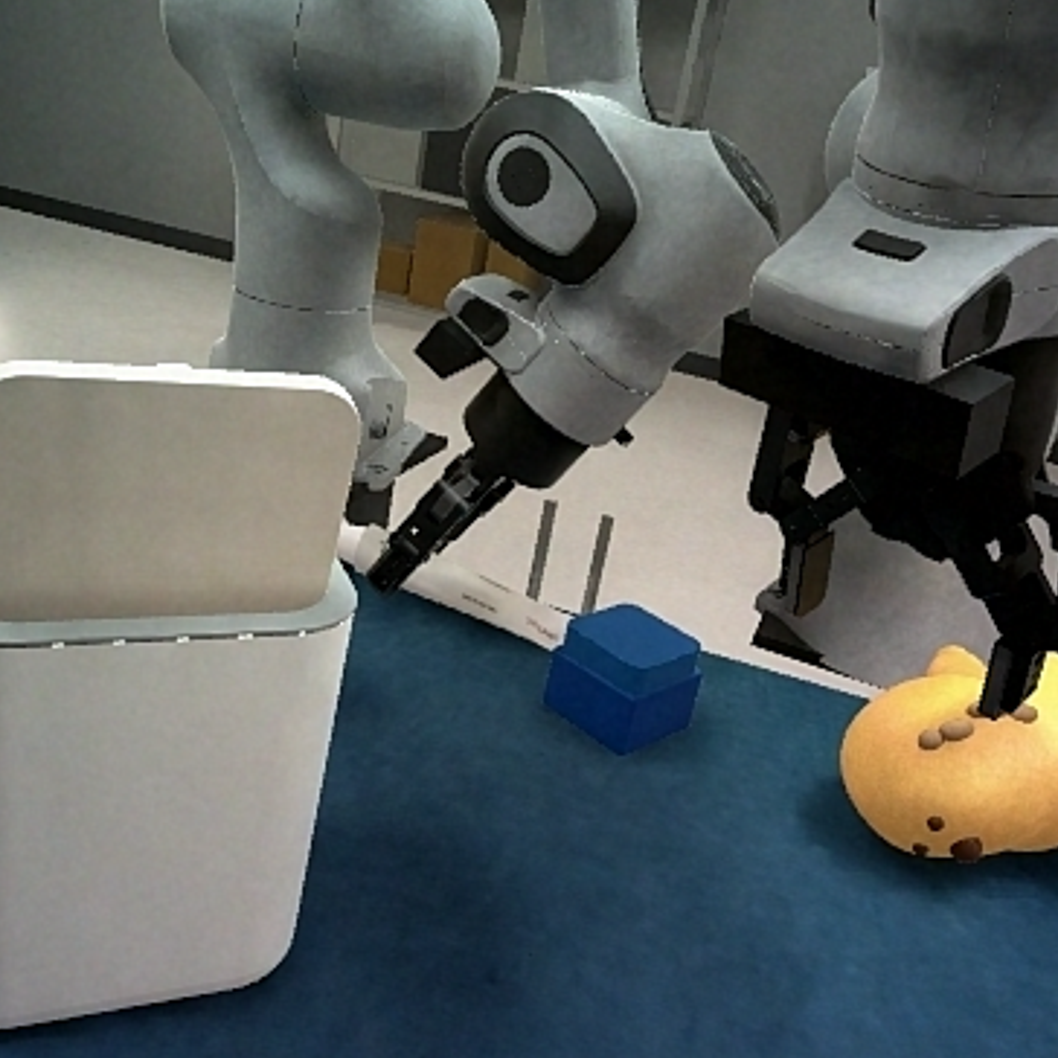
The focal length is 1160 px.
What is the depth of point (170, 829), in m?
0.397
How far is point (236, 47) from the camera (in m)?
0.820
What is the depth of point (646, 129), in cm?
64.1
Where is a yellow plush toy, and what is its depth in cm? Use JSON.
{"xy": [925, 751], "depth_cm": 57.1}
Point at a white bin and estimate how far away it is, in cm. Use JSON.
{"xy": [71, 832], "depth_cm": 38.2}
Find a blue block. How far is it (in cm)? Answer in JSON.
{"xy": [608, 661], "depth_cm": 64.7}
